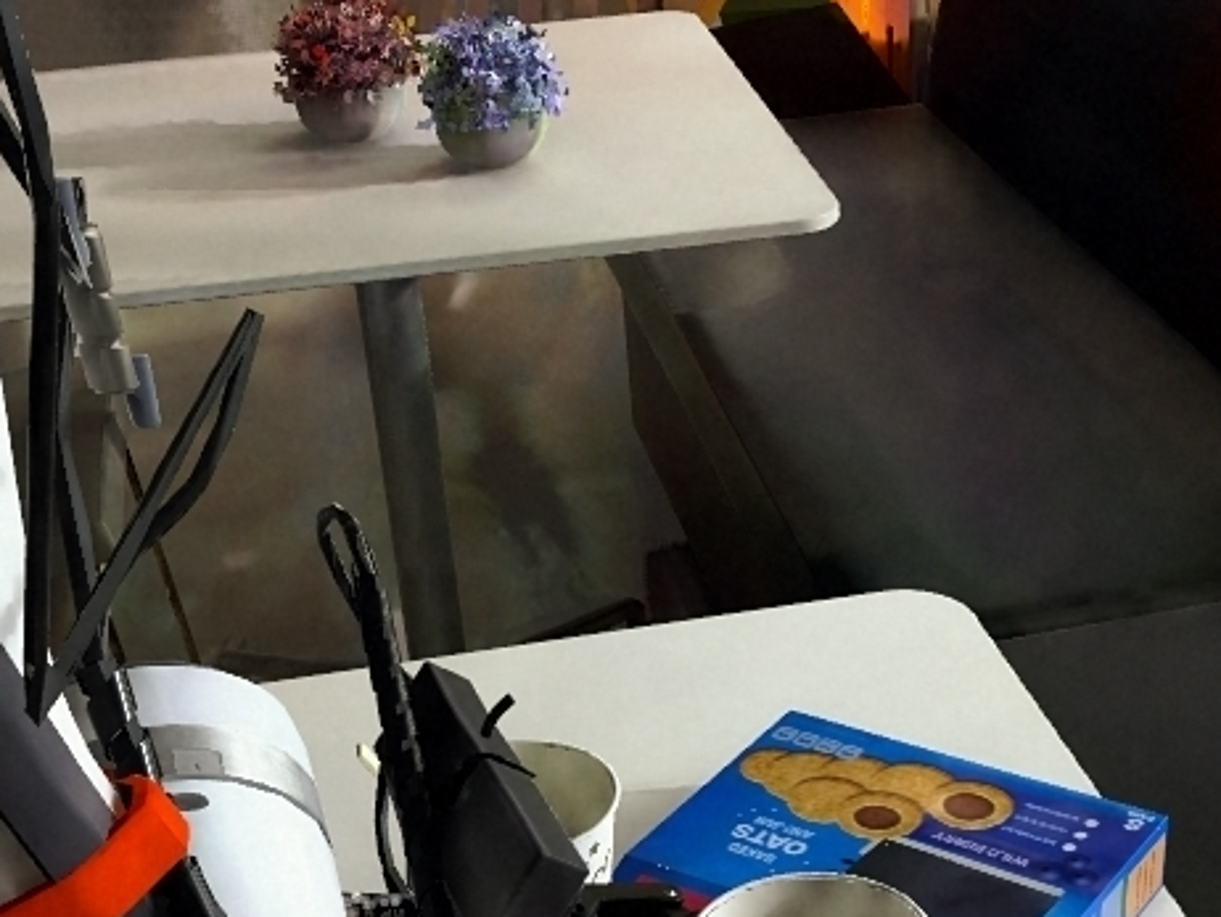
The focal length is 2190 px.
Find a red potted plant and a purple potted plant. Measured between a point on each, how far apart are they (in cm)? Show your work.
Red potted plant: at (342, 99), depth ~ 204.6 cm
Purple potted plant: at (477, 120), depth ~ 193.5 cm
Offset across the image ~ 14.6 cm
Depth offset = 204.6 - 193.5 = 11.1 cm
Distance = sqrt(offset across the image**2 + depth offset**2) = sqrt(14.6**2 + 11.1**2) = 18.3 cm
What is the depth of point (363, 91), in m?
2.024
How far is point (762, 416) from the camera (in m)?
2.127
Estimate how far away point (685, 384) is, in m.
2.379
